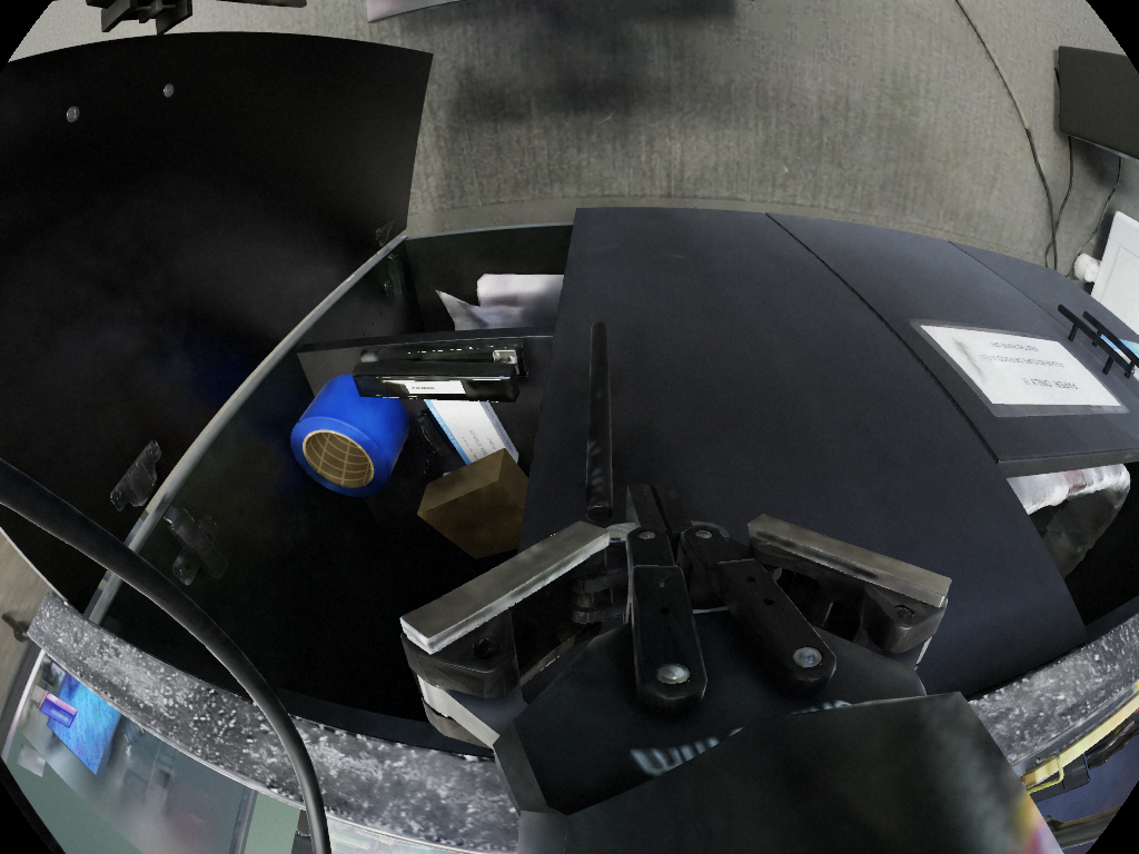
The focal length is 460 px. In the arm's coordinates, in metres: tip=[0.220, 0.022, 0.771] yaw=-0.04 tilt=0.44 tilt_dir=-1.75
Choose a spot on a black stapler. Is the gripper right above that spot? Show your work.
Black stapler: pixel (453, 371)
Going straight down, the gripper lands at: (609, 174)
Gap right in the image: about -0.141 m
Gap up in the image: about -0.080 m
Image right, in the arm's axes = (cos(yaw), sin(yaw)) = (cos(-0.04), sin(-0.04)) = (0.999, -0.040)
Image up, in the arm's axes = (-sin(yaw), cos(yaw)) = (0.040, 0.999)
Move = gap right * image right + gap up * image up = -0.141 * (0.999, -0.040) + (-0.080) * (0.040, 0.999) = (-0.144, -0.074) m
Goal = tip + move = (0.220, 0.022) + (-0.144, -0.074) = (0.076, -0.052) m
Length of the move = sqrt((-0.144)^2 + (-0.074)^2) = 0.162 m
Lined up (within 0.02 m)? 0.162 >= 0.02, so no
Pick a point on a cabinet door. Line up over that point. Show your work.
Cabinet door: pixel (1002, 365)
Going straight down, the gripper lands at: (609, 174)
Gap right in the image: about 0.372 m
Gap up in the image: about -0.017 m
Image right, in the arm's axes = (cos(yaw), sin(yaw)) = (cos(-0.04), sin(-0.04)) = (0.999, -0.040)
Image up, in the arm's axes = (-sin(yaw), cos(yaw)) = (0.040, 0.999)
Move = gap right * image right + gap up * image up = 0.372 * (0.999, -0.040) + (-0.017) * (0.040, 0.999) = (0.371, -0.032) m
Goal = tip + move = (0.220, 0.022) + (0.371, -0.032) = (0.591, -0.010) m
Length of the move = sqrt(0.371^2 + (-0.032)^2) = 0.372 m
Already lined up (within 0.02 m)? 0.372 >= 0.02, so no
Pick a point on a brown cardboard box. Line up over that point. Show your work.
Brown cardboard box: pixel (485, 500)
Going straight down, the gripper lands at: (609, 174)
Gap right in the image: about -0.126 m
Gap up in the image: about -0.221 m
Image right, in the arm's axes = (cos(yaw), sin(yaw)) = (cos(-0.04), sin(-0.04)) = (0.999, -0.040)
Image up, in the arm's axes = (-sin(yaw), cos(yaw)) = (0.040, 0.999)
Move = gap right * image right + gap up * image up = -0.126 * (0.999, -0.040) + (-0.221) * (0.040, 0.999) = (-0.135, -0.216) m
Goal = tip + move = (0.220, 0.022) + (-0.135, -0.216) = (0.085, -0.194) m
Length of the move = sqrt((-0.135)^2 + (-0.216)^2) = 0.255 m
Already lined up (within 0.02 m)? 0.255 >= 0.02, so no
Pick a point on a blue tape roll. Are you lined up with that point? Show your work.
Blue tape roll: pixel (326, 438)
Going straight down, the gripper lands at: (609, 174)
Gap right in the image: about -0.313 m
Gap up in the image: about -0.176 m
Image right, in the arm's axes = (cos(yaw), sin(yaw)) = (cos(-0.04), sin(-0.04)) = (0.999, -0.040)
Image up, in the arm's axes = (-sin(yaw), cos(yaw)) = (0.040, 0.999)
Move = gap right * image right + gap up * image up = -0.313 * (0.999, -0.040) + (-0.176) * (0.040, 0.999) = (-0.320, -0.163) m
Goal = tip + move = (0.220, 0.022) + (-0.320, -0.163) = (-0.100, -0.141) m
Length of the move = sqrt((-0.320)^2 + (-0.163)^2) = 0.359 m
Lined up (within 0.02 m)? 0.359 >= 0.02, so no
